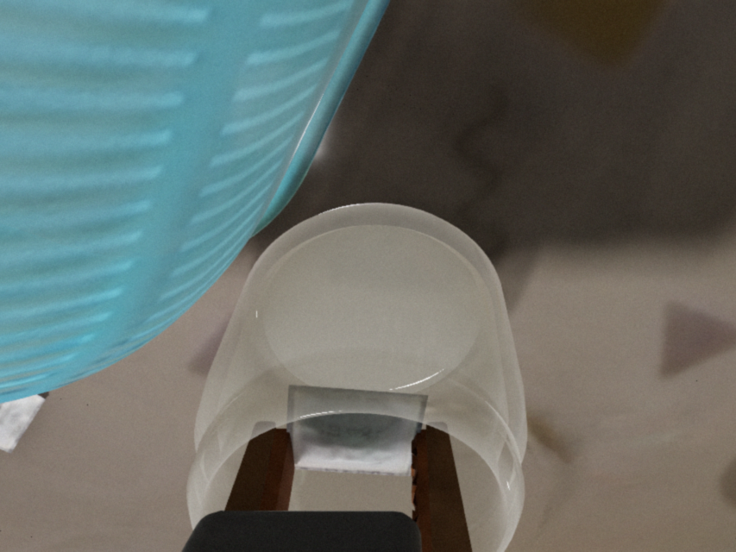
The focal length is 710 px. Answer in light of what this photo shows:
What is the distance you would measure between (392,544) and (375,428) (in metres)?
0.072

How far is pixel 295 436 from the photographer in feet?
0.478

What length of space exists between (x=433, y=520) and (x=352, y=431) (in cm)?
2.5

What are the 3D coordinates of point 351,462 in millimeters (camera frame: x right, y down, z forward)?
(-3, 40, 150)

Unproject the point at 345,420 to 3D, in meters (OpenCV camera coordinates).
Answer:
(-0.004, 0.028, 0.138)

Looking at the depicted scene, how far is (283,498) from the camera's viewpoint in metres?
0.137

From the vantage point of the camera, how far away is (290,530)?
7.0 centimetres

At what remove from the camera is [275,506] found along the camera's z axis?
129 millimetres

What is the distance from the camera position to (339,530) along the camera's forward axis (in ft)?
0.230

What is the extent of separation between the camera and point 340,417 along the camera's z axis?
0.138 metres

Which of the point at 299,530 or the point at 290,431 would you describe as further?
the point at 290,431

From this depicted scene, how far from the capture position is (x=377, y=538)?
0.069 meters

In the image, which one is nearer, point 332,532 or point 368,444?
point 332,532

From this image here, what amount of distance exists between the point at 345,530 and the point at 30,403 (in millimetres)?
172

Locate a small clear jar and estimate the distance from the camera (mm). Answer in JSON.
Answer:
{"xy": [409, 320], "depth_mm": 131}

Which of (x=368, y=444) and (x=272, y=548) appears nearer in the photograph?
(x=272, y=548)

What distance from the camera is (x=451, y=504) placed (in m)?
0.127

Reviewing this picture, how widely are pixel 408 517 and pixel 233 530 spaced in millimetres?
18
